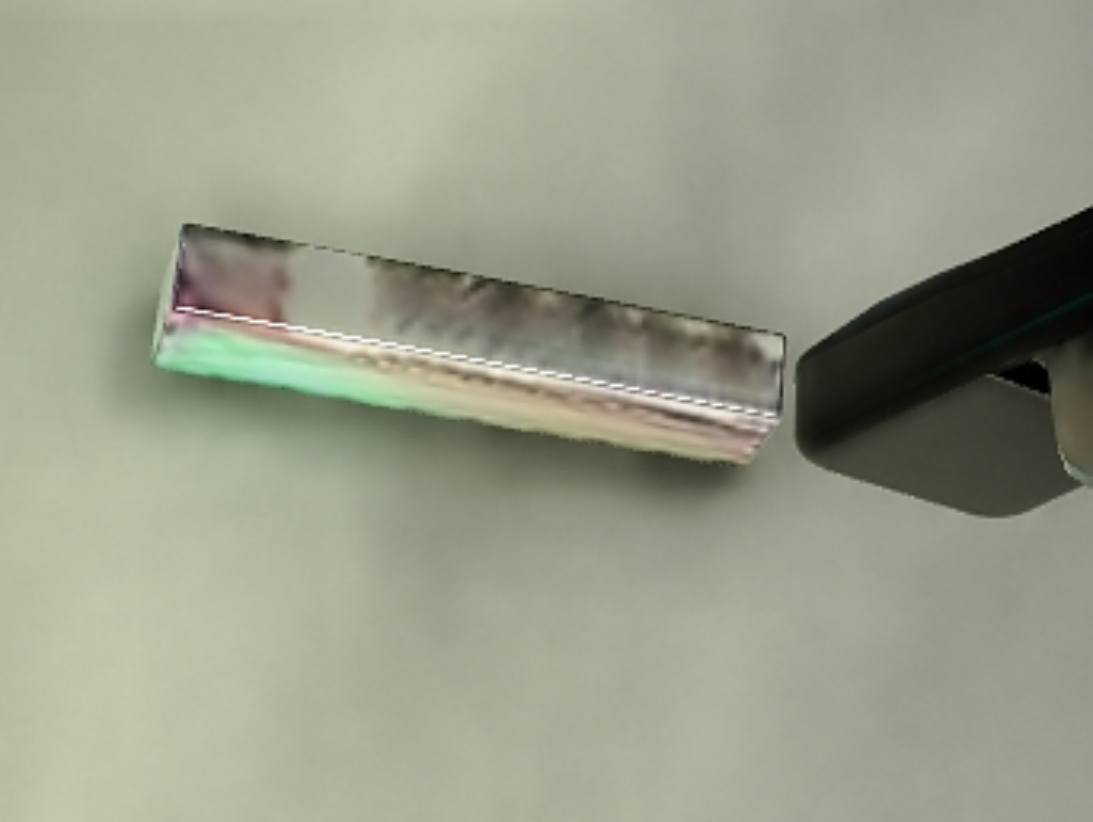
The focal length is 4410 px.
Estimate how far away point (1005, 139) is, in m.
0.433
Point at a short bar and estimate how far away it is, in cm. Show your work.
Pixel: (634, 372)
Endpoints: (159, 293), (782, 401)
Apparent size = √((782 − 159)² + (401 − 293)²) = 632 px
Real size ≈ 5.8 cm
Distance = focal length × real size / apparent size = 4410 × 5.8 / 632 = 40.5 cm
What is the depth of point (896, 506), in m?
0.416
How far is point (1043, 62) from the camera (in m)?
0.438
